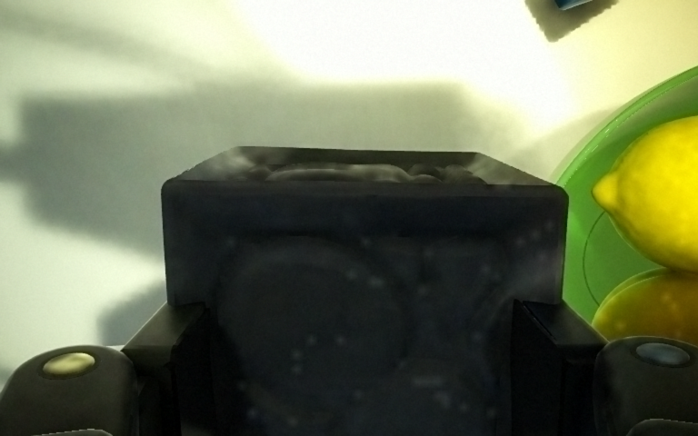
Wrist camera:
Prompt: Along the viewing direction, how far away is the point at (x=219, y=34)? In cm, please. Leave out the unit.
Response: 23.2

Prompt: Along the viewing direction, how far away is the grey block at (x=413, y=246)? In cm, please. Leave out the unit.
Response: 8.8

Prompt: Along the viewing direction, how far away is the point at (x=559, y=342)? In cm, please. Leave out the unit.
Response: 7.2

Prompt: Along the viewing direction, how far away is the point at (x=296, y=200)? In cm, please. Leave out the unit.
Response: 8.4

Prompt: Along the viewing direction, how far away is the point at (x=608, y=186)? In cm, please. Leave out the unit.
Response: 20.9

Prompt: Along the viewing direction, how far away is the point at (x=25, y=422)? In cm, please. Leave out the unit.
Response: 4.9

